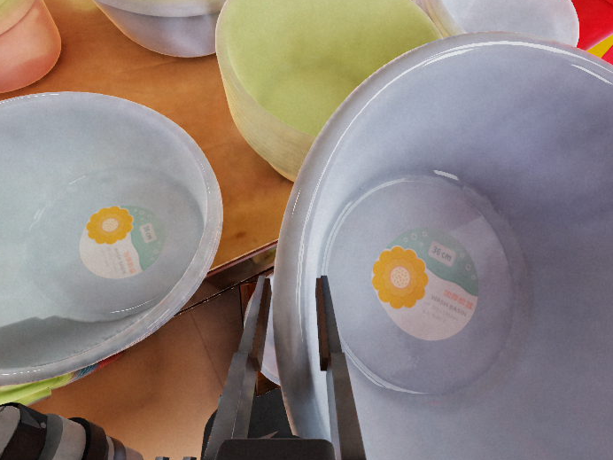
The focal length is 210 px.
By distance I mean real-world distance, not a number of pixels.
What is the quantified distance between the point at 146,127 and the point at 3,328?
316 millimetres

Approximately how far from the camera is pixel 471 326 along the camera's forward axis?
9.87 inches

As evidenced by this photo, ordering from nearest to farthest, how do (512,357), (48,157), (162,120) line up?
(512,357)
(162,120)
(48,157)

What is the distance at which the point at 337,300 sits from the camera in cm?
22.7

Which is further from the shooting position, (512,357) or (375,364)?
(512,357)

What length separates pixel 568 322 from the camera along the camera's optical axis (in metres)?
0.231

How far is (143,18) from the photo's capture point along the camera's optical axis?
406mm

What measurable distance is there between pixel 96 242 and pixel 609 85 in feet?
2.074

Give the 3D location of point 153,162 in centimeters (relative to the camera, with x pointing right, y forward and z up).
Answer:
(-28.2, 38.0, 12.1)

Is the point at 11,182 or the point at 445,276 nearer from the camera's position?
the point at 445,276

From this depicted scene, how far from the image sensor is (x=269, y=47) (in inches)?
15.98

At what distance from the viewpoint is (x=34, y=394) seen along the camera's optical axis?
0.601 metres

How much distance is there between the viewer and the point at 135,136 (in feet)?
1.115

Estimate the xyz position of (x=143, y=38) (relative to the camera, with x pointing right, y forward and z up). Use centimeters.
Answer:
(-35.2, 45.4, 40.9)

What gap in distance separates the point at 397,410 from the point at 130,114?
19.90 inches

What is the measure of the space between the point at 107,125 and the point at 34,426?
0.374 metres

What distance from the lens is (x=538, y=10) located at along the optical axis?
19.66 inches

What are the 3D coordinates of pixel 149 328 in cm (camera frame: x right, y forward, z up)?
(-17.7, 22.4, -11.2)

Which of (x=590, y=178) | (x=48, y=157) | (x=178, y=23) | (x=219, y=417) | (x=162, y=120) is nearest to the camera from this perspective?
(x=219, y=417)

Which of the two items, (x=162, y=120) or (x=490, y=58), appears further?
(x=162, y=120)

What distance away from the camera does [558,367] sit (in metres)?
0.219

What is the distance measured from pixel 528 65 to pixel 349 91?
0.359 metres

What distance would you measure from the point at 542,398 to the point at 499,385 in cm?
3.2
